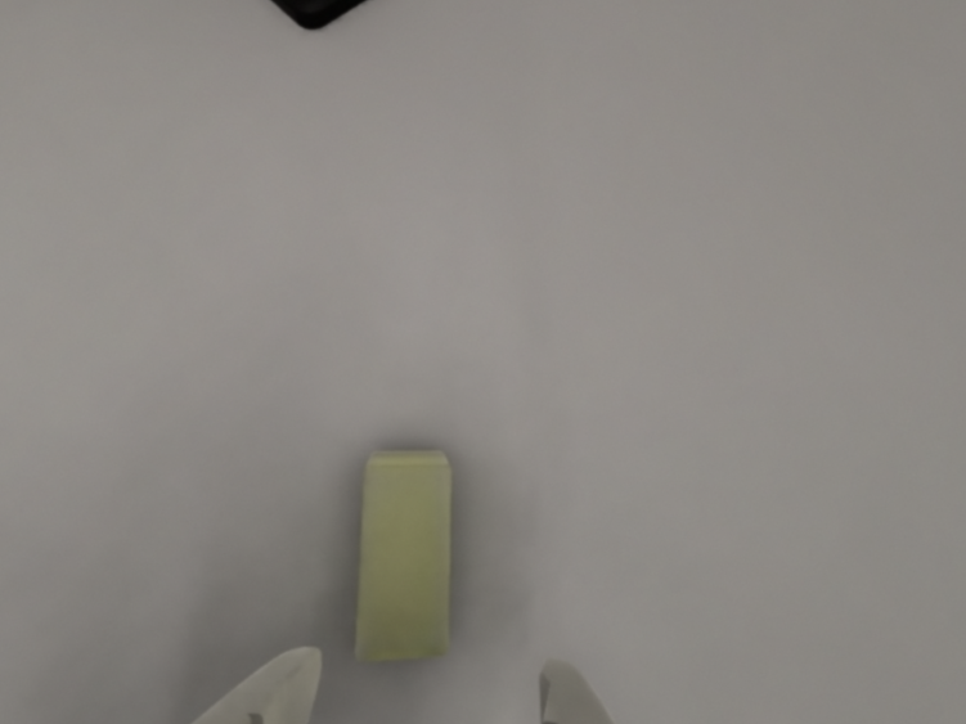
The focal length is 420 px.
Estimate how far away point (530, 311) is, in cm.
12.7
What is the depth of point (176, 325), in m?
0.114
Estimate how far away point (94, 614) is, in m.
0.101
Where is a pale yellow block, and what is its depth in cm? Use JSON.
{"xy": [394, 572], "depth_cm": 9.3}
